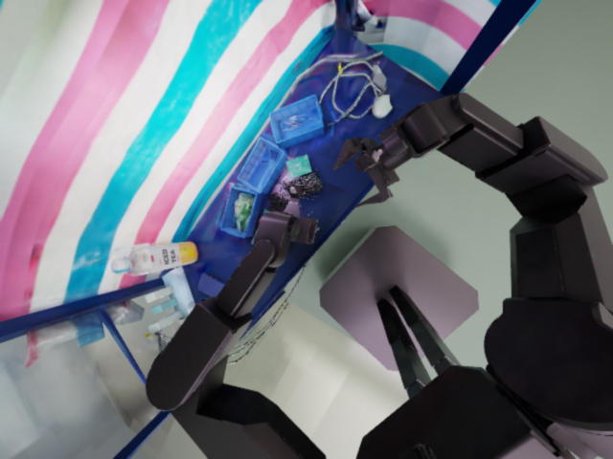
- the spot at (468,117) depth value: 30.8 centimetres
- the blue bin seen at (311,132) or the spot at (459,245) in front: The blue bin seen at (311,132)
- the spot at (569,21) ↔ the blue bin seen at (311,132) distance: 162.9 centimetres
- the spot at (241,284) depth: 34.8 centimetres
